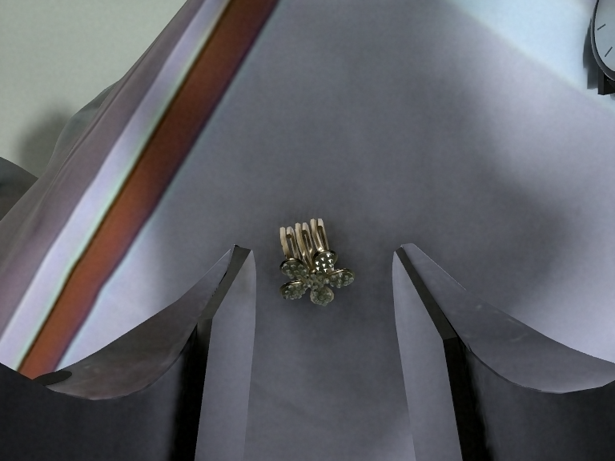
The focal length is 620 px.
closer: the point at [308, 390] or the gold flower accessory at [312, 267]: The gold flower accessory at [312, 267]
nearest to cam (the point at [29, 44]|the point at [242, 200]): The point at [242, 200]
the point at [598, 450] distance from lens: 0.048 m
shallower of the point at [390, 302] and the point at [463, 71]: The point at [463, 71]
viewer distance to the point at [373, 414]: 0.188 m
